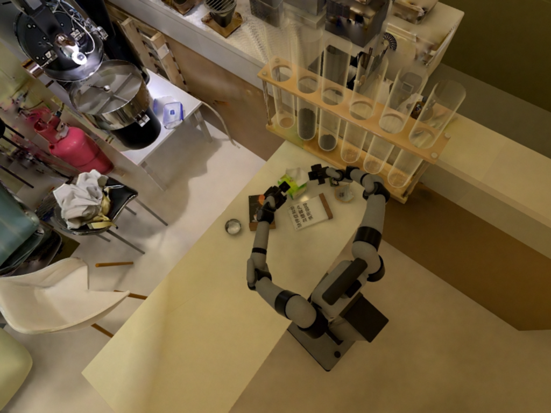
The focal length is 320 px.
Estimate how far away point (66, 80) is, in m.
1.917
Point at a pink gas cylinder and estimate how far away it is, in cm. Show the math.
Position in the image: (82, 148)
Edge pixels: (58, 158), (87, 134)
Size in the image = √((87 - 58)² + (158 - 134)²) = 38 px
True size ≈ 29.8 cm
Distance from the camera = focal length · true size / size in the image = 320 · 29.8 / 38 = 250.9 cm
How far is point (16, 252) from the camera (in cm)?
212.7
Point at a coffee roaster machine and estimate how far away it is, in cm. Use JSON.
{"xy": [47, 43], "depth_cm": 176.3}
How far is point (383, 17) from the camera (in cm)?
167.8
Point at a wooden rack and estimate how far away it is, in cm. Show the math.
Position in the image: (347, 102)
Edge pixels: (258, 72), (443, 148)
Size in the image = √((443 - 258)² + (148 - 72)²) = 200 px
True size ≈ 85.4 cm
Distance from the camera = focal length · true size / size in the image = 320 · 85.4 / 200 = 136.6 cm
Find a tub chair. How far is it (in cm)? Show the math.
Position in the image: (69, 301)
Edge pixels: (71, 331), (75, 257)
Size in the image = √((75 - 71)² + (331 - 257)²) = 74 px
True size ≈ 47.3 cm
Distance from the camera = focal length · true size / size in the image = 320 · 47.3 / 74 = 204.5 cm
